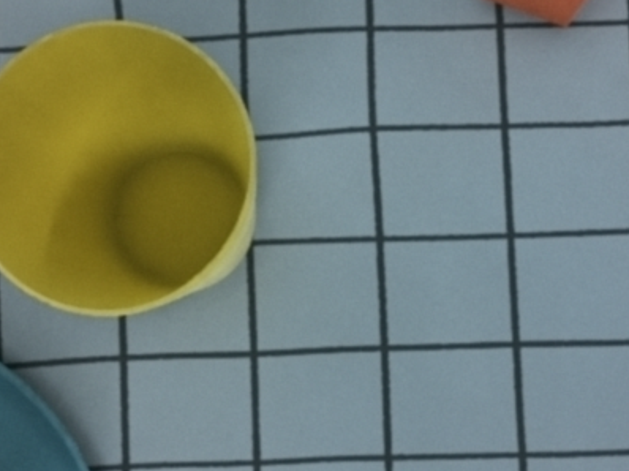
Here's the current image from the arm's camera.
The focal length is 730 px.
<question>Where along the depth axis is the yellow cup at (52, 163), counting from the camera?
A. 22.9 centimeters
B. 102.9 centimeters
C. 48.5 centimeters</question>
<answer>A. 22.9 centimeters</answer>
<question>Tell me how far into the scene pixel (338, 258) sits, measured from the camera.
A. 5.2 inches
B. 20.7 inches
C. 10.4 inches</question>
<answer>C. 10.4 inches</answer>
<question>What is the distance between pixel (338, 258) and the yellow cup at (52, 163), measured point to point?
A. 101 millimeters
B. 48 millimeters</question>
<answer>A. 101 millimeters</answer>
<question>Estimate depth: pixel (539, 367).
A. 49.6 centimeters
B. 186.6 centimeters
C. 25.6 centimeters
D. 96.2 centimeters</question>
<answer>C. 25.6 centimeters</answer>
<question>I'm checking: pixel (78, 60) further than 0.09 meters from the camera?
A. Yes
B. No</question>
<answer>A. Yes</answer>
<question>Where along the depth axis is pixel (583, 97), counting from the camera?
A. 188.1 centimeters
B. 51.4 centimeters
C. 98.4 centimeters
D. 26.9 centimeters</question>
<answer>D. 26.9 centimeters</answer>
